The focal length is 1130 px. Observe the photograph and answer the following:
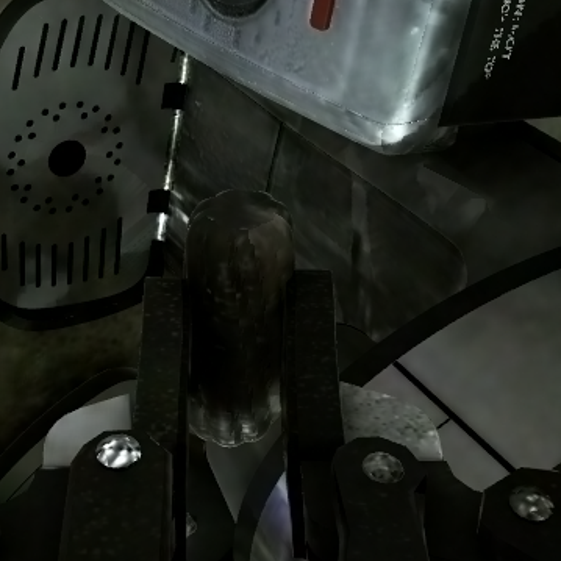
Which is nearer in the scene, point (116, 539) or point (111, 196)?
point (116, 539)

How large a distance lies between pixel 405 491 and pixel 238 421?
0.178ft

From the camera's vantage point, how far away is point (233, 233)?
6.34 inches

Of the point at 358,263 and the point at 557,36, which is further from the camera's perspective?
the point at 358,263

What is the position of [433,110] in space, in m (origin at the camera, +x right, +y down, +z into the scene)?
(0.044, -0.049, 0.326)

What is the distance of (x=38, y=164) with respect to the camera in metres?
0.488

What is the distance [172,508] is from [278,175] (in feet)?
1.061

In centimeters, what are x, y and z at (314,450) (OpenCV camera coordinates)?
(0.4, 2.1, 14.3)

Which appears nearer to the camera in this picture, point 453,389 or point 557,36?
point 453,389

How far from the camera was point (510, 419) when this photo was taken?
275mm

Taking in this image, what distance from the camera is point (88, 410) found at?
0.497ft

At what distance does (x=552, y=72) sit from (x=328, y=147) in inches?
4.06

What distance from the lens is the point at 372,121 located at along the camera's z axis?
32.8 centimetres

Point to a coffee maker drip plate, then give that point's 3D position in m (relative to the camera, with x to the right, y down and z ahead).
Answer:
(128, 199), at (-0.071, -0.038, 0.524)

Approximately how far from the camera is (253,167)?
1.540ft

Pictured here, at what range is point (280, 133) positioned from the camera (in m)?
0.450

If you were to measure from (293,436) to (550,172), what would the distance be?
9.52 inches

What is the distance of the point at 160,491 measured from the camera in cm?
13.0
